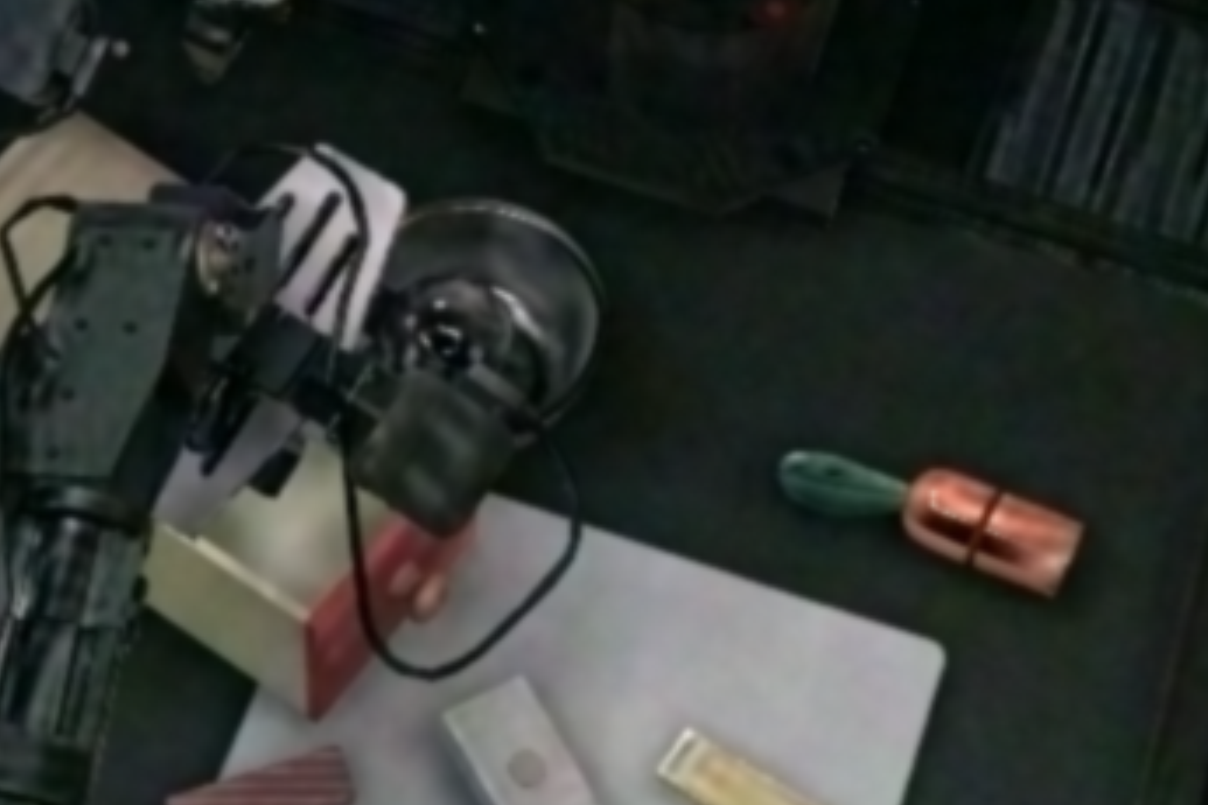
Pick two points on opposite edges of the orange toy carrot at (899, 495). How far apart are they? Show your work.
Physical size ≈ 13.3 cm
Opposite edges: (788, 455), (1070, 558)
Apparent size = √((1070 - 788)² + (558 - 455)²) = 300 px
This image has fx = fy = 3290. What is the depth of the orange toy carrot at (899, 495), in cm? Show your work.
Depth = focal length · physical size / apparent size = 3290 · 13.3 / 300 = 145.9 cm
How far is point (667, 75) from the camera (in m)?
1.522
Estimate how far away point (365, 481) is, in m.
1.168
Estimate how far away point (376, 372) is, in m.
1.183
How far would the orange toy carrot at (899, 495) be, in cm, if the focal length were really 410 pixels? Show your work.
Depth = focal length · physical size / apparent size = 410 · 13.3 / 300 = 18.2 cm
